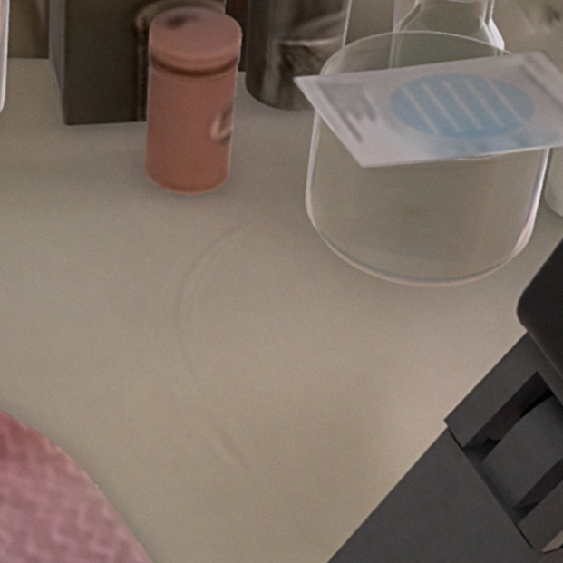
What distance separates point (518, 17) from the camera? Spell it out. forty-three inches
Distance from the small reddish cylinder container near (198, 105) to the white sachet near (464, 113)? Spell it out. five inches
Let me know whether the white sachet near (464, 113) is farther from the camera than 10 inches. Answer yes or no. yes
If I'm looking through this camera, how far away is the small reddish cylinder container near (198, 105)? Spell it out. thirty-six inches
